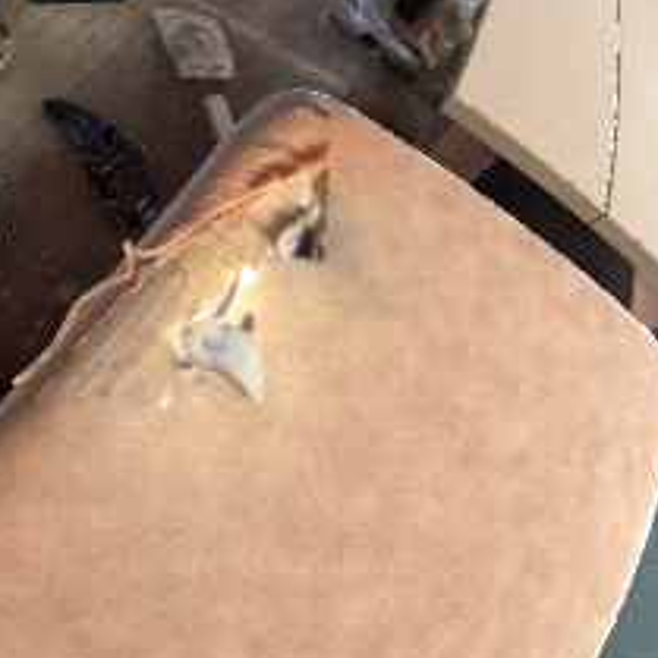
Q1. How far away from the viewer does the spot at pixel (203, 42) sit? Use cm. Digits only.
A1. 86.0

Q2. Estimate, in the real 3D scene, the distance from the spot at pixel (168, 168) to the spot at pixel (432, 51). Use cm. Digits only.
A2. 61.6

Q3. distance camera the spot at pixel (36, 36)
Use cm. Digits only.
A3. 80.3

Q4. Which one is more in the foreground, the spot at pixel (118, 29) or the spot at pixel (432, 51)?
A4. spot at pixel (118, 29)

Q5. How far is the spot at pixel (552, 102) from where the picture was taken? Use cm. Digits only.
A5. 46.2

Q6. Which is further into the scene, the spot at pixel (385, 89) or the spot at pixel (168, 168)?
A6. spot at pixel (385, 89)

